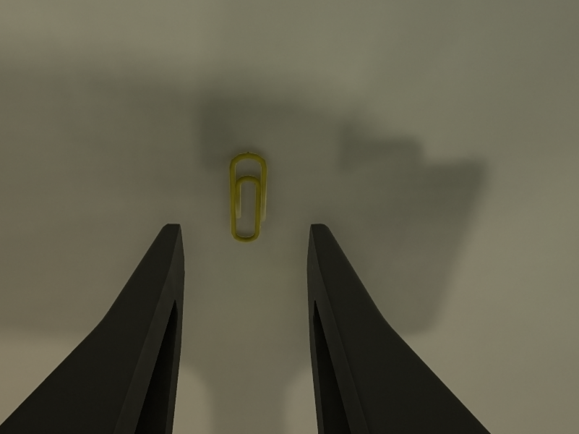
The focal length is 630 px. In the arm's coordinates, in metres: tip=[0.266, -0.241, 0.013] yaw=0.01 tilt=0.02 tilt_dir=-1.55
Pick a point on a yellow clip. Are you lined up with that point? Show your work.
Yellow clip: pixel (261, 198)
Spot straight below the gripper: (246, 190)
Offset right in the picture ≈ 0.003 m
Offset up in the picture ≈ -0.001 m
Picture right, in the arm's axes = (cos(yaw), sin(yaw)) = (cos(0.01), sin(0.01)) = (1.000, 0.010)
Picture up, in the arm's axes = (-sin(yaw), cos(yaw)) = (-0.010, 1.000)
Move = offset right × picture right + offset up × picture up = 0.003 × (1.000, 0.010) + (-0.001) × (-0.010, 1.000) = (0.003, -0.001) m
New position = tip + move = (0.266, -0.241) + (0.003, -0.001) = (0.269, -0.242) m
Distance to move = √(0.003² + (-0.001)²) = 0.003 m
Lined up (within 0.02 m)? 0.003 < 0.02, so yes
